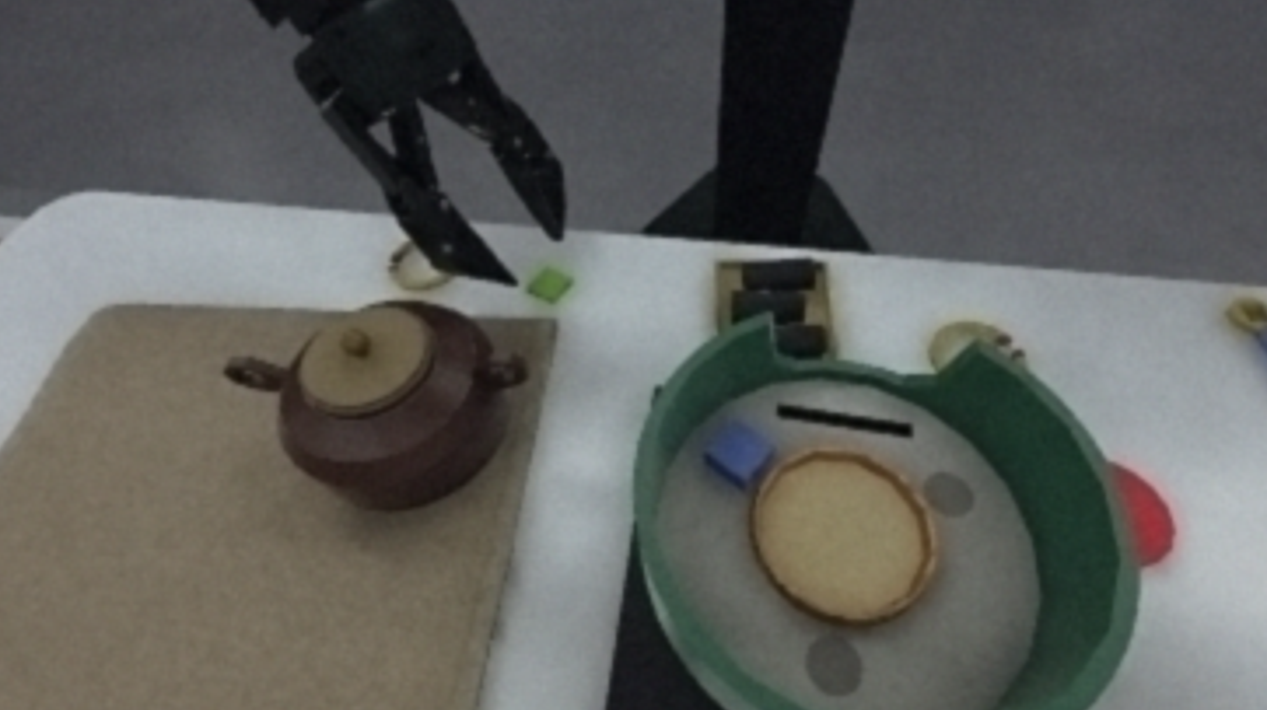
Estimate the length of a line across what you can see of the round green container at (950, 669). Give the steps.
Real size ~ 16.9 cm
Edges: (633, 516), (1140, 584)
Apparent size = sqrt((1140 - 633)**2 + (584 - 516)**2) = 512 px
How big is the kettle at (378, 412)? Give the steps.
Real size ~ 12.5 cm
Edges: (283, 449), (522, 357)
Apparent size = sqrt((522 - 283)**2 + (449 - 357)**2) = 256 px
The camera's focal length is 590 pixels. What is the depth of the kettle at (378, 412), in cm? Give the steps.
Depth = focal length * real size / apparent size = 590 * 12.5 / 256 = 28.8 cm
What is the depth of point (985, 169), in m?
1.682
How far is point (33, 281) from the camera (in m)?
0.454
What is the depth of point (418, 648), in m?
0.280
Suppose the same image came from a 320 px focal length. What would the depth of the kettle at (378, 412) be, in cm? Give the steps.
Depth = focal length * real size / apparent size = 320 * 12.5 / 256 = 15.6 cm
